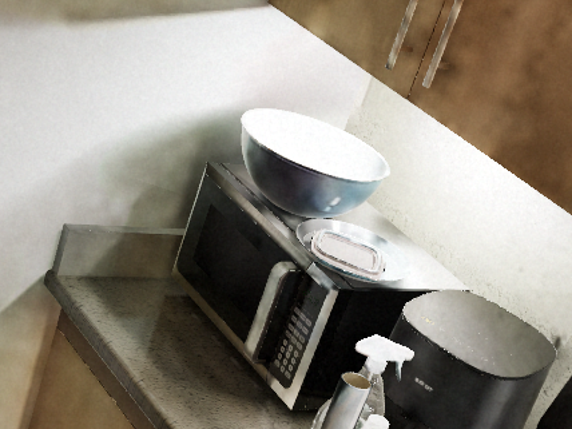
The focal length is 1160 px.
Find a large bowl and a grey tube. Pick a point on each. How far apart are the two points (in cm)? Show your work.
Large bowl: pixel (294, 143), depth ≈ 222.9 cm
Grey tube: pixel (357, 396), depth ≈ 164.5 cm
Difference across the image ≈ 50.0 cm
Depth difference = 222.9 − 164.5 = 58.4 cm
Distance = √(difference across the image² + depth difference²) = √(50.0² + 58.4²) = 76.9 cm
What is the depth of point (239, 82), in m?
2.197
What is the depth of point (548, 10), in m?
1.659
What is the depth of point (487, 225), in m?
2.149
